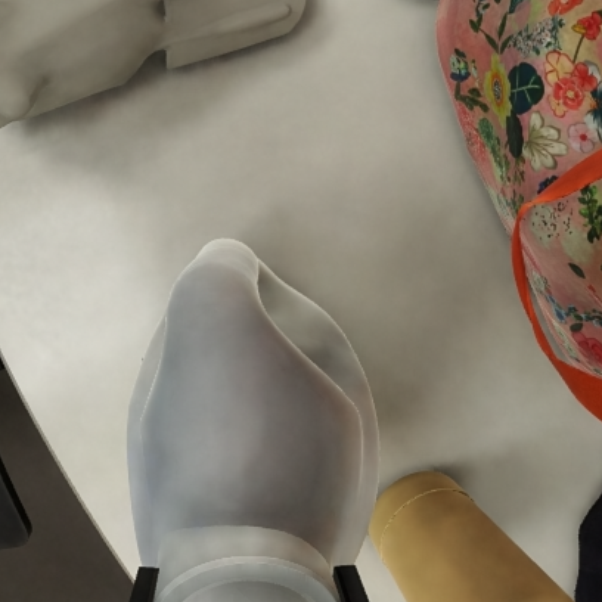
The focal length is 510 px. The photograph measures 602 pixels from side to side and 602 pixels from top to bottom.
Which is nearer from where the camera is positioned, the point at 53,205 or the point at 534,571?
the point at 534,571

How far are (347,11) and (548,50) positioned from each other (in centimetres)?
19.0

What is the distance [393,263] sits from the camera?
410 millimetres

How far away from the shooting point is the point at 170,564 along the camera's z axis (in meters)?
0.133

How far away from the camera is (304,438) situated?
0.508 feet

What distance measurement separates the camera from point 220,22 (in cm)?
32.5

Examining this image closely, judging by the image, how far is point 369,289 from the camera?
409 mm

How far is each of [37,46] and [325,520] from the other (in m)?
0.307

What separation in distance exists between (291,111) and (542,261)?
0.723ft

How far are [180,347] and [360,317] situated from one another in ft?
0.860

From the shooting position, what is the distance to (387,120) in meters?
0.397

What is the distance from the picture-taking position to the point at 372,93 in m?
0.392

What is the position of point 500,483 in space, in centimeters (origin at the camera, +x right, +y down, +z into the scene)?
(19.8, 17.6, 45.5)

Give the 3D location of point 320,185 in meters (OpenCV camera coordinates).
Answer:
(0.016, -0.090, 0.393)

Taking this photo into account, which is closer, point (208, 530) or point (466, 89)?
point (208, 530)

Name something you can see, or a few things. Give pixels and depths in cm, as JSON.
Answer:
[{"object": "yellow bottle", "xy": [418, 530], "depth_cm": 35.6}, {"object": "white detergent jug", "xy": [239, 387], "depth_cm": 15.4}]

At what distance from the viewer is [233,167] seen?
380mm

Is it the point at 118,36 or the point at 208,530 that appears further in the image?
the point at 118,36
